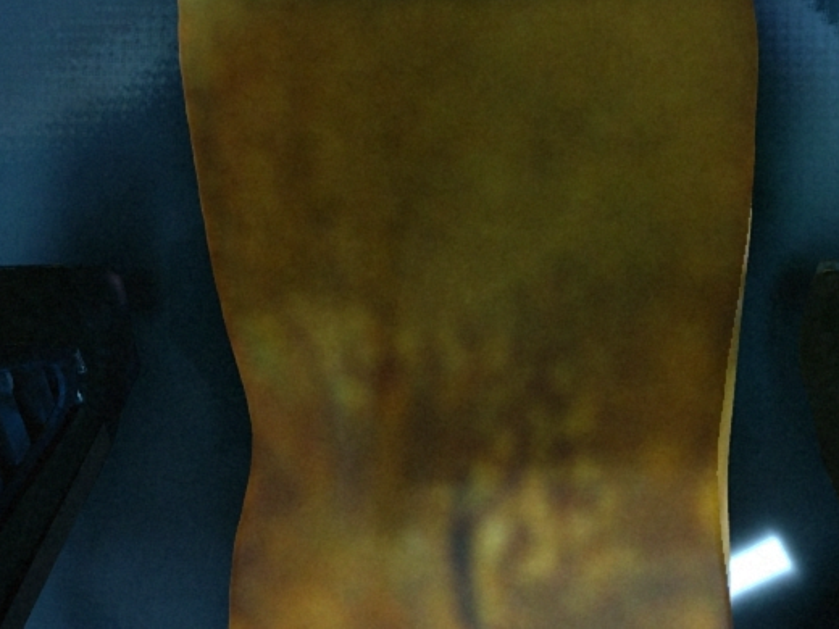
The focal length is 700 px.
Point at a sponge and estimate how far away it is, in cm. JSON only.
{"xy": [394, 223], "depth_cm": 7.1}
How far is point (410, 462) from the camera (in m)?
0.07
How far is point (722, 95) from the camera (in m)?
0.07
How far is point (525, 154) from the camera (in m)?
0.07
